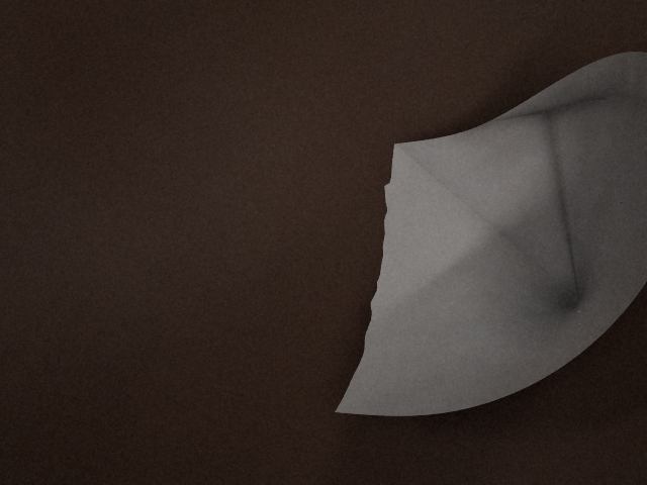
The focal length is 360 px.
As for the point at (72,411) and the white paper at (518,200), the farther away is the point at (72,411).
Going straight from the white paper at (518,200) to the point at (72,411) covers 5.8 inches.
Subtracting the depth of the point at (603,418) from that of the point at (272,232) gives 1.2 inches.
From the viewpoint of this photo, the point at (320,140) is 4.3 inches away.
